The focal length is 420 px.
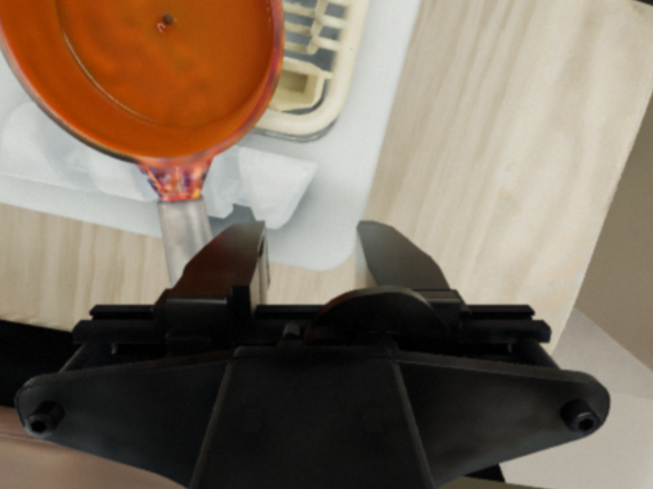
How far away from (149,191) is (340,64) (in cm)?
9.3

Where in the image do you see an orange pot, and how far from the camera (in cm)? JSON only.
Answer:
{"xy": [186, 50], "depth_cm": 14.9}

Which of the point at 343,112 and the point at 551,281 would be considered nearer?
the point at 343,112

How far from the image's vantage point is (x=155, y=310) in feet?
0.300

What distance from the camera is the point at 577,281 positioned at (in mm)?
297

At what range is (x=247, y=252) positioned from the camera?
0.104 meters

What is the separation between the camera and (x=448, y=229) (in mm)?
281

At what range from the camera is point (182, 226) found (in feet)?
0.508

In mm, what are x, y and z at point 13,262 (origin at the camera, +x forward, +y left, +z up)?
(275, 209, -11)

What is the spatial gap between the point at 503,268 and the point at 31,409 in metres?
0.278

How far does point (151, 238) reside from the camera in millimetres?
274

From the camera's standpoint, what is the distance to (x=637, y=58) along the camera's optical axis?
25.0 centimetres

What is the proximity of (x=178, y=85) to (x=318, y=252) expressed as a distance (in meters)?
0.092

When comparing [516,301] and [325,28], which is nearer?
[325,28]

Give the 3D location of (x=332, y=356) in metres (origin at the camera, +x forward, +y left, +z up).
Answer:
(0.072, -0.001, -0.018)

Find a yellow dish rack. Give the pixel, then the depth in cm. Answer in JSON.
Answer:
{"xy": [295, 92], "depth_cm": 19.7}

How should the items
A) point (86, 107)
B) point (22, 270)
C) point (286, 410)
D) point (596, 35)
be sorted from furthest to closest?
1. point (22, 270)
2. point (596, 35)
3. point (86, 107)
4. point (286, 410)

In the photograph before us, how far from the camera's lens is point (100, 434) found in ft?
0.251
